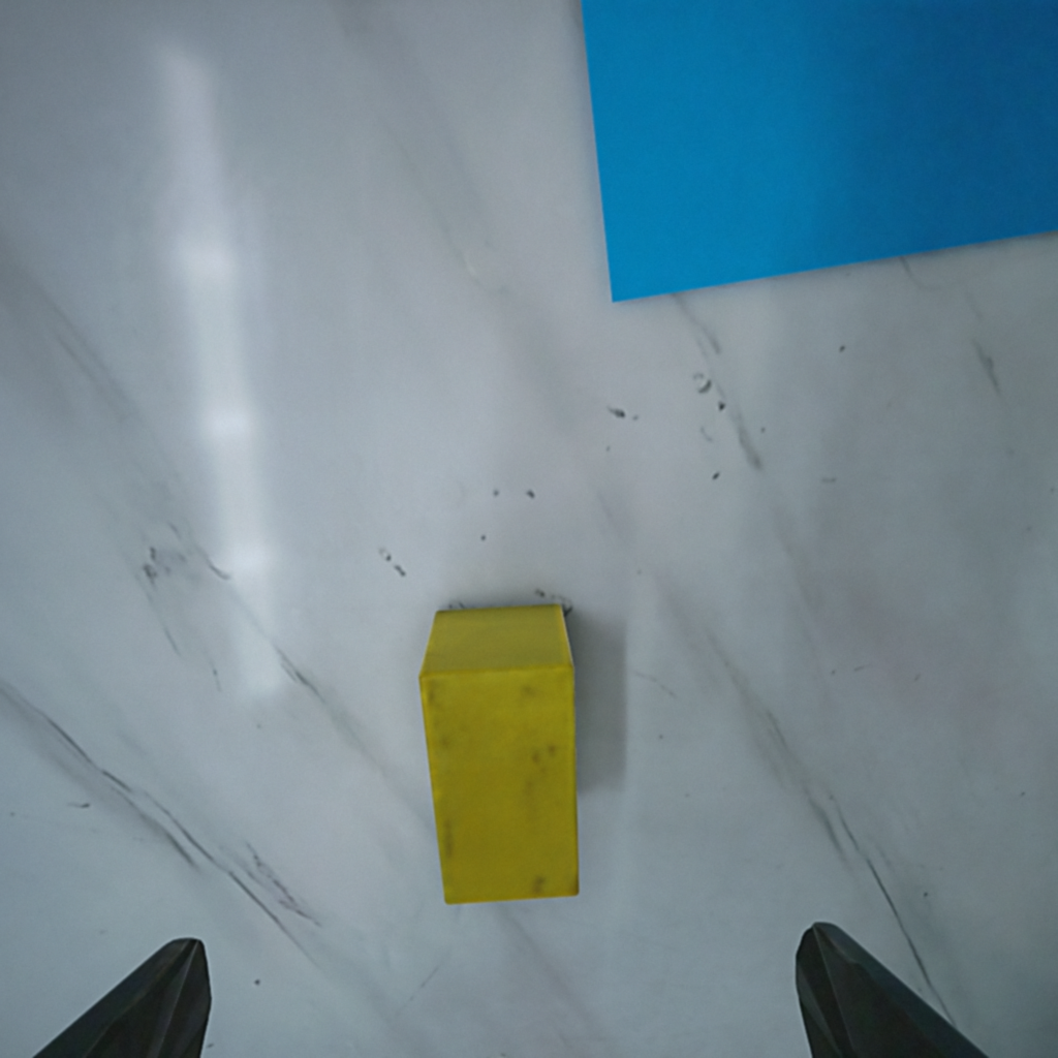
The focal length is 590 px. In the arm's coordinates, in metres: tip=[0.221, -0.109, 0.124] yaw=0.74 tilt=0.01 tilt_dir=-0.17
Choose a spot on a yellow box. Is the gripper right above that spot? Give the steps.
Yellow box: pixel (504, 783)
Where the gripper would land: (507, 792)
Error right in the image ≈ -0.001 m
Error up in the image ≈ 0.002 m
Image right, in the arm's axes = (cos(yaw), sin(yaw)) = (cos(0.74), sin(0.74)) = (0.738, 0.674)
Image up, in the arm's axes = (-sin(yaw), cos(yaw)) = (-0.674, 0.738)
Move = error right × image right + error up × image up = -0.001 × (0.738, 0.674) + 0.002 × (-0.674, 0.738) = (-0.002, 0.001) m
Goal = tip + move = (0.221, -0.109) + (-0.002, 0.001) = (0.219, -0.108) m
Length of the move = √((-0.002)² + 0.001²) = 0.002 m
Lined up (within 0.02 m)? 0.002 < 0.02, so yes
